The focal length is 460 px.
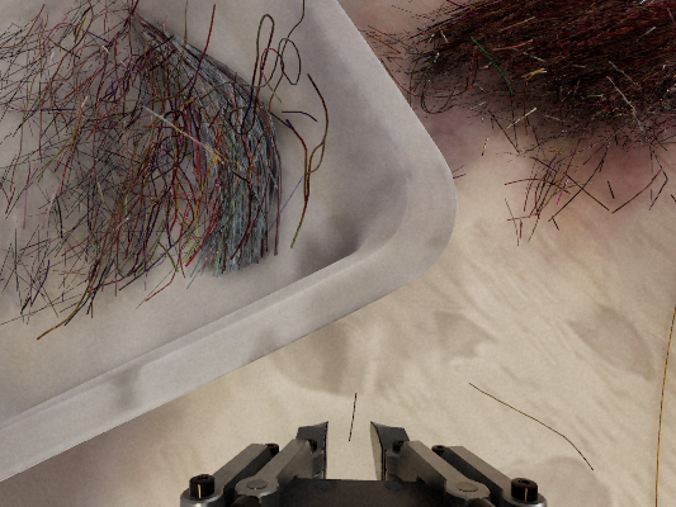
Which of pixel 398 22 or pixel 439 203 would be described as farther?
pixel 398 22

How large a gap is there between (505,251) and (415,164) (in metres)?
0.107

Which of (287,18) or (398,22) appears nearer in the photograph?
(287,18)

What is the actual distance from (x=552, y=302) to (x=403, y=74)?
0.599 feet

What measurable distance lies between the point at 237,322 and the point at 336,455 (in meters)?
0.103

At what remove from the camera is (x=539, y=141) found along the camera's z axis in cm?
29.7

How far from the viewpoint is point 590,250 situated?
0.278 metres

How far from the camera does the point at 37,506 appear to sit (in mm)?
226

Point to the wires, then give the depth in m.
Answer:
(244, 185), 0.277 m

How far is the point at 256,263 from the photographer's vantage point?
0.886ft

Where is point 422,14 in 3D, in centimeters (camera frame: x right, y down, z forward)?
(6.4, -17.9, 34.7)

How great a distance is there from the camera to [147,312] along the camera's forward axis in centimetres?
25.9

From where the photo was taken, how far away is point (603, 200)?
0.952 ft

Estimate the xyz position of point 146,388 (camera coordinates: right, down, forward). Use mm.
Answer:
(-69, 49, 167)

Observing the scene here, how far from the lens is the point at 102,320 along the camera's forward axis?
0.257m

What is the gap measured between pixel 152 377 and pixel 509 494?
12.3 cm

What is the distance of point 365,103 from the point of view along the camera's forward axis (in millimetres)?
216

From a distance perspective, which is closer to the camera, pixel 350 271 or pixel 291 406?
pixel 350 271
